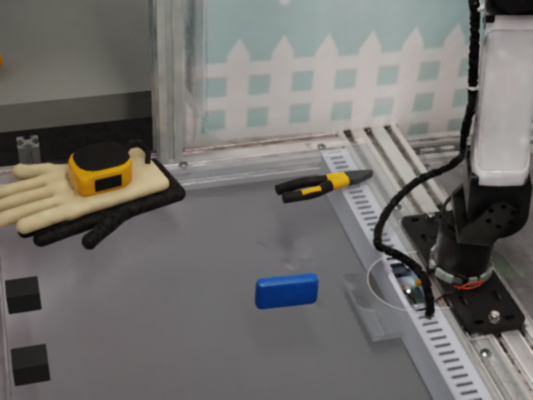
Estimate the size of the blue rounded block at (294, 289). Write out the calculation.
Actual size ~ 6.8 cm
Edges: (254, 294), (317, 287)
Apparent size = sqrt((317 - 254)**2 + (294 - 287)**2) = 63 px
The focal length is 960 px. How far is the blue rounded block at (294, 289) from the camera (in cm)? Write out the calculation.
Depth = focal length * actual size / apparent size = 960 * 6.8 / 63 = 103.6 cm
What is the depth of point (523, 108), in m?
0.94
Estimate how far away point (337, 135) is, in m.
1.32
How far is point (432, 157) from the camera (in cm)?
131.2
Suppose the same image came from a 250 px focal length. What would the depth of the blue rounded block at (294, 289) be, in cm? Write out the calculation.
Depth = focal length * actual size / apparent size = 250 * 6.8 / 63 = 27.0 cm
